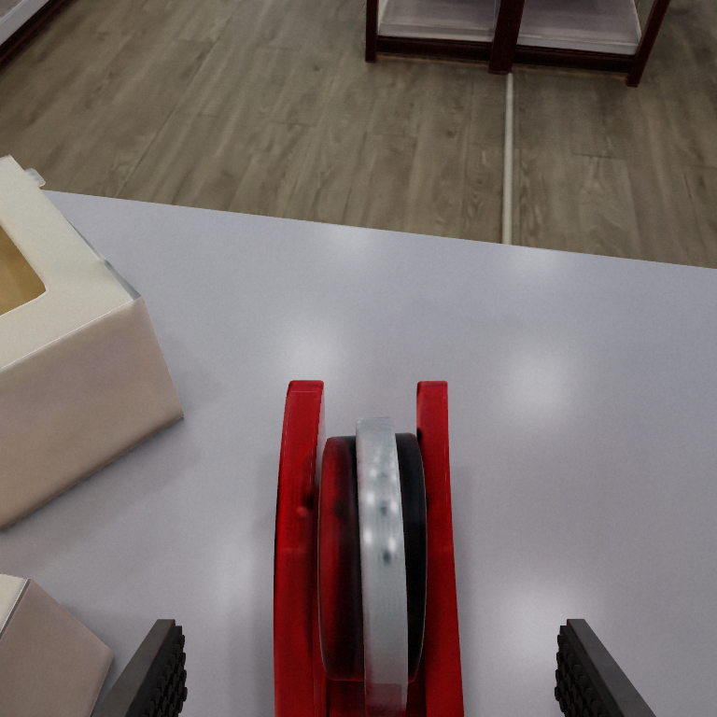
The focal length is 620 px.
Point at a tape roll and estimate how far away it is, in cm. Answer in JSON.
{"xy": [354, 608], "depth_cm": 17.1}
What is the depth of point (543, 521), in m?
0.291
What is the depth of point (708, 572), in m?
0.277
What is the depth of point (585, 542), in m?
0.284
